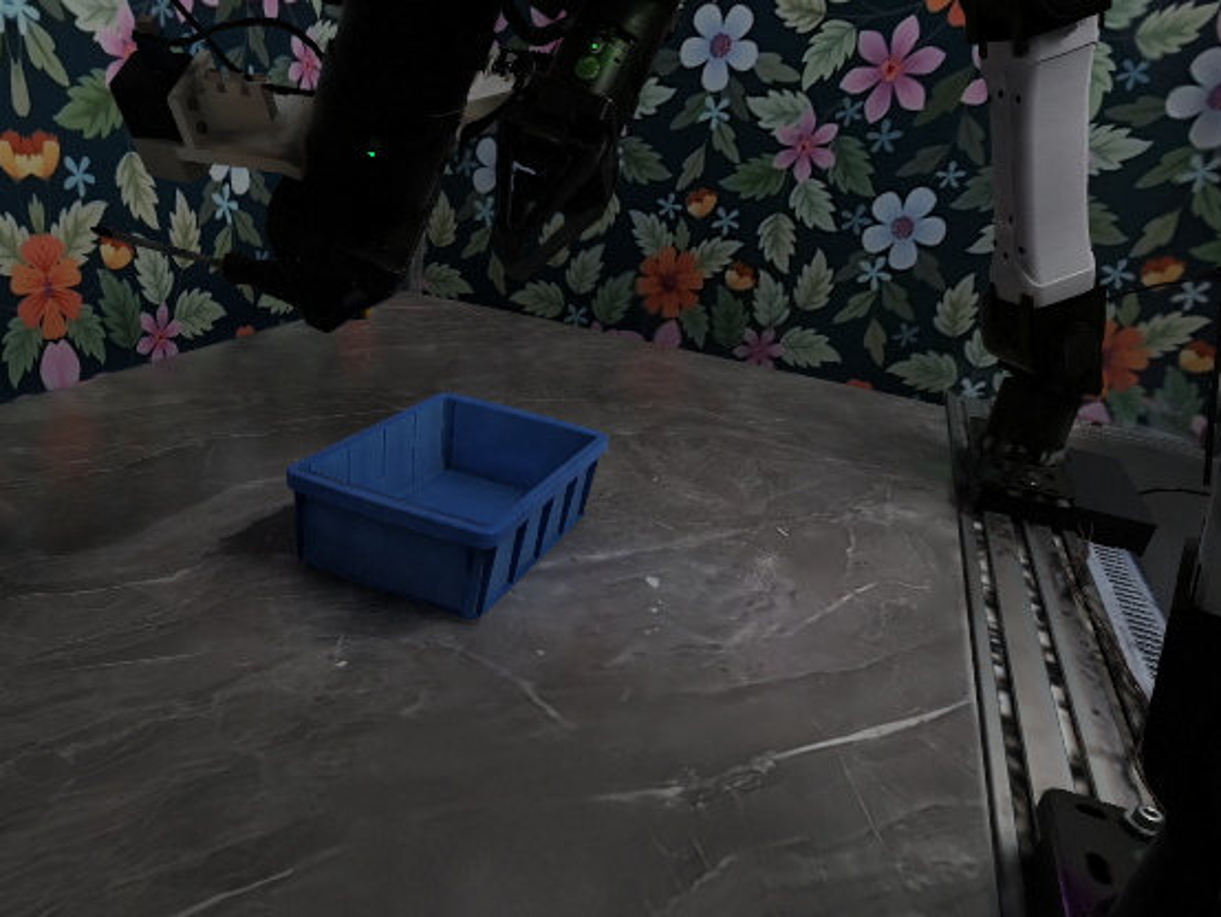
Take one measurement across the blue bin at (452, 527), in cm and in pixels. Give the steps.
Actual size ≈ 17.3 cm
Edges: (315, 452), (563, 535)
Size in the image = √((563 - 315)² + (535 - 452)²) = 262 px
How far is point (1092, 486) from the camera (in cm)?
76.6
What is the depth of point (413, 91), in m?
0.353
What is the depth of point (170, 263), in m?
0.874
